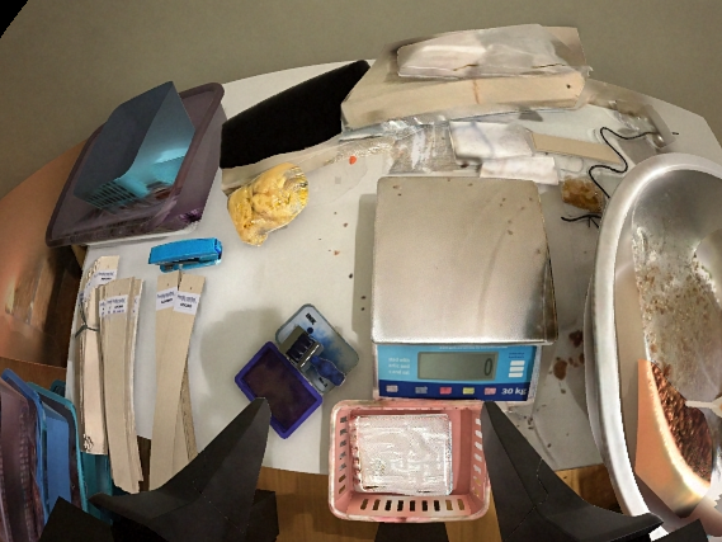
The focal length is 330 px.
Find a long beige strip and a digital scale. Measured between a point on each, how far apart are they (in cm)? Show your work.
Long beige strip: pixel (159, 429), depth ~ 35.7 cm
Digital scale: pixel (426, 330), depth ~ 32.1 cm
Difference across the image ~ 39.4 cm
Depth difference = 35.7 - 32.1 = 3.6 cm
Distance = sqrt(difference across the image**2 + depth difference**2) = sqrt(39.4**2 + 3.6**2) = 39.6 cm
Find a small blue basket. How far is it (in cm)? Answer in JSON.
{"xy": [118, 185], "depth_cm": 29.4}
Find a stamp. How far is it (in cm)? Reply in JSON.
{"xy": [291, 349], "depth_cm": 38.2}
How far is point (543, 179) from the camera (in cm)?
44.6
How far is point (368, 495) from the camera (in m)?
0.353
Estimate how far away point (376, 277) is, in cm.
33.8
